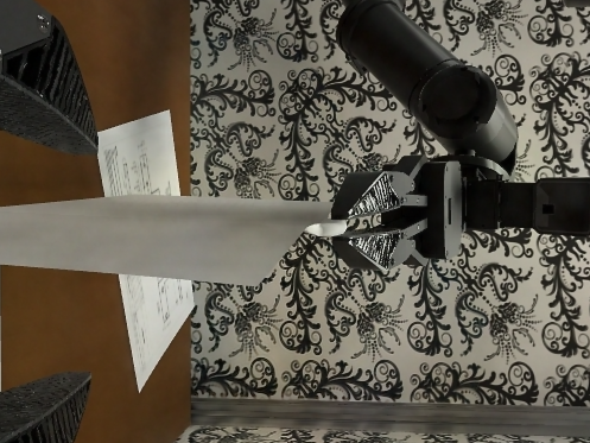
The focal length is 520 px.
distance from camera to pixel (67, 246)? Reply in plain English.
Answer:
Relative to the camera, pixel (67, 246) sits at a depth of 0.23 meters.
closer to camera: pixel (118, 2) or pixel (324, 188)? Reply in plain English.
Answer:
Depth-wise, of pixel (118, 2) and pixel (324, 188), the nearer is pixel (118, 2).
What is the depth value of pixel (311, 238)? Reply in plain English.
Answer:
Relative to the camera, pixel (311, 238) sits at a depth of 0.85 meters.
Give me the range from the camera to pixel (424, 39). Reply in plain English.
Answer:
From where the picture was taken, pixel (424, 39) is about 0.56 meters away.
